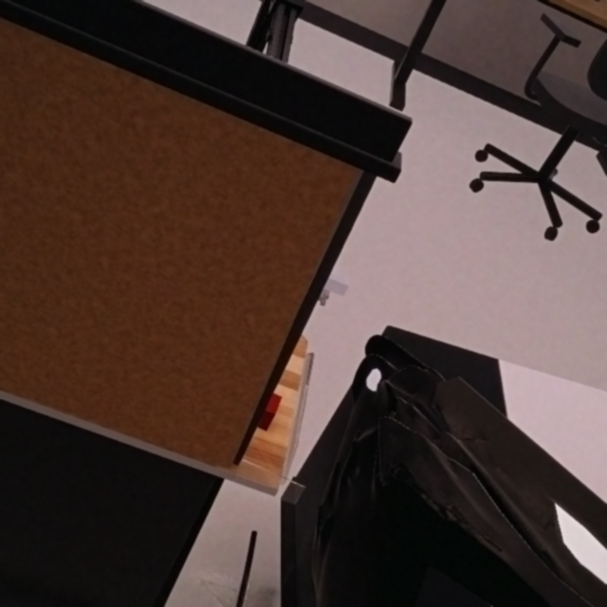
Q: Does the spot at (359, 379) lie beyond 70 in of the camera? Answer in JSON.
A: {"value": false}
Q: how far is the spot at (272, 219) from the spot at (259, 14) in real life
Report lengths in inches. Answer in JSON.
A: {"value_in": 14.8}
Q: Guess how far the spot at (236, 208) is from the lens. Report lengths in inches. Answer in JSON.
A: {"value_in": 20.5}
